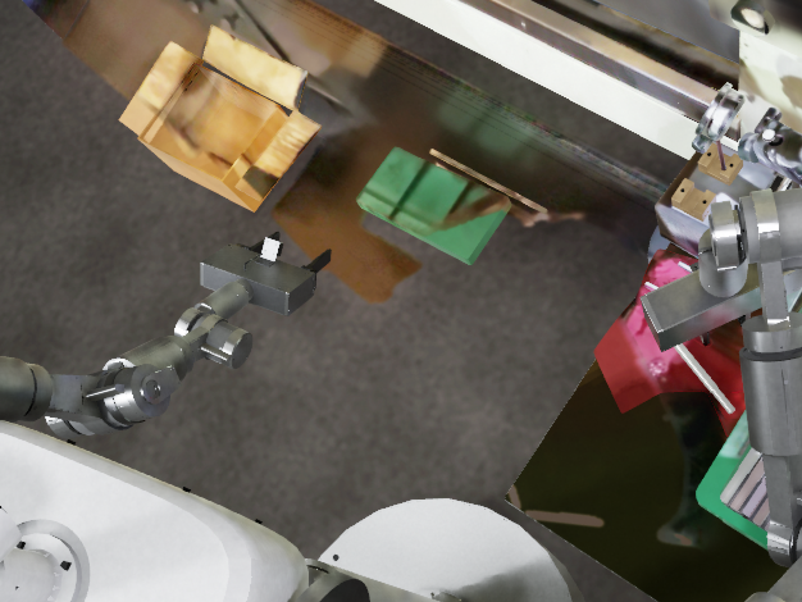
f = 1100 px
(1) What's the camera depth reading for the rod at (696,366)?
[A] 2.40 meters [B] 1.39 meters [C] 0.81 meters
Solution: [B] 1.39 meters
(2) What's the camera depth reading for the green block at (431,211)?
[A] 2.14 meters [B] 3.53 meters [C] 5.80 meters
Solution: [A] 2.14 meters
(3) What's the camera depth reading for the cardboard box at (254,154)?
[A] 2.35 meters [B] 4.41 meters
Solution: [A] 2.35 meters
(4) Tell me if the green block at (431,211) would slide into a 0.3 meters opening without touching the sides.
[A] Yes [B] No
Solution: [A] Yes
